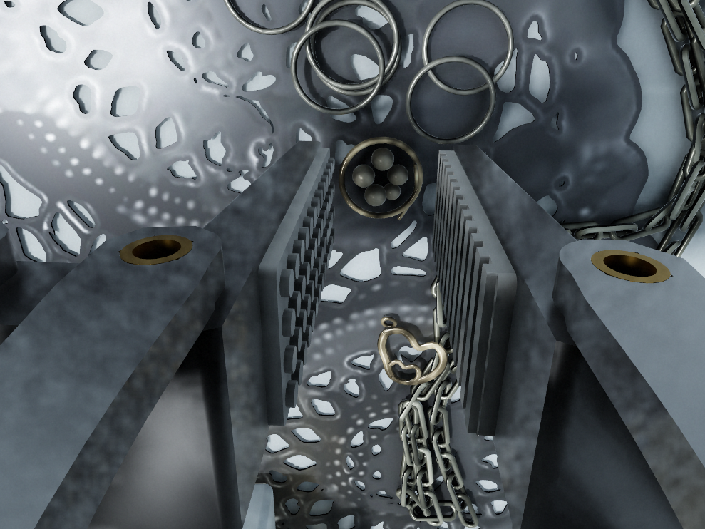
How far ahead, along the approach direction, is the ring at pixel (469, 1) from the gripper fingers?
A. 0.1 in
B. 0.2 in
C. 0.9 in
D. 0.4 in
C.
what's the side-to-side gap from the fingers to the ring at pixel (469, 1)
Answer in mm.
18 mm right
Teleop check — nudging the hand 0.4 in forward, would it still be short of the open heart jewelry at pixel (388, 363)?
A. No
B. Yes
B.
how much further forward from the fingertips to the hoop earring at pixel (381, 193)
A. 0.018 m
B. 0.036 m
A.
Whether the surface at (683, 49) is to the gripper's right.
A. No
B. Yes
B.
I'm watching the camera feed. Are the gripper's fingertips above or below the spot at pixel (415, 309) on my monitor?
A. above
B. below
A.
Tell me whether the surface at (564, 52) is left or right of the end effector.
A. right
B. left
A.
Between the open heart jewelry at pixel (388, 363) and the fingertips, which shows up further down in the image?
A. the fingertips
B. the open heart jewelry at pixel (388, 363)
B.
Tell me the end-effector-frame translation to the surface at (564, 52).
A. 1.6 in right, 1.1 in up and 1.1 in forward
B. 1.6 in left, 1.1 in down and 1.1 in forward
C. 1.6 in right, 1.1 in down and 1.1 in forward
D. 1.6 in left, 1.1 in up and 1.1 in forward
A.
